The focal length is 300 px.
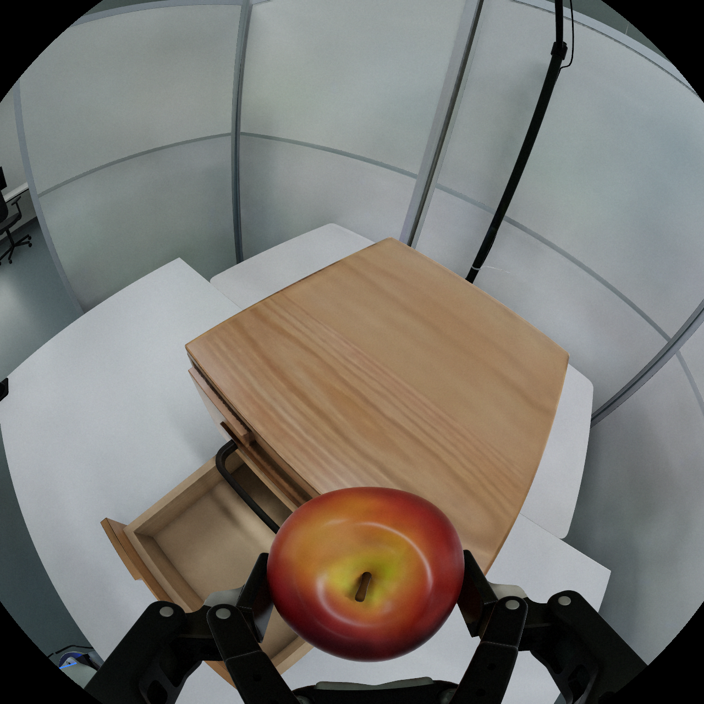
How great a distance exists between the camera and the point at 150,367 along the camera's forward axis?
599 mm

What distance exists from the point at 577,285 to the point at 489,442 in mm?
804

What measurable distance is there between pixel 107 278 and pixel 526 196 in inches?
69.97

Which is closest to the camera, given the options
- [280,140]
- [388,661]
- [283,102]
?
[388,661]

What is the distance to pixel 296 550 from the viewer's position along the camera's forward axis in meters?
0.09

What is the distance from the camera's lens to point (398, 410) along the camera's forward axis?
254 mm

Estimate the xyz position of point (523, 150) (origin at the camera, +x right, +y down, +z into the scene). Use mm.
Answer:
(445, -520, 555)

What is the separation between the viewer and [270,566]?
0.09 meters

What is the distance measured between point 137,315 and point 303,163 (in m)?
0.86

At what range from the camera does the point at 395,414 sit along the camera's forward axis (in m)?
0.25

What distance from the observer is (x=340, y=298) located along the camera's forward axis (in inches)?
13.30

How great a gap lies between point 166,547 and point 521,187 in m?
1.15

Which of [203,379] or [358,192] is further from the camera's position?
[358,192]

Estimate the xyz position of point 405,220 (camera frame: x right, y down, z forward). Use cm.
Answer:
(18.7, -46.5, 96.9)

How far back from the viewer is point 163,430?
1.680 feet

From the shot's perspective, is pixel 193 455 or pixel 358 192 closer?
pixel 193 455

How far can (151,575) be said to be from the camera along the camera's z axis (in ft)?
0.81
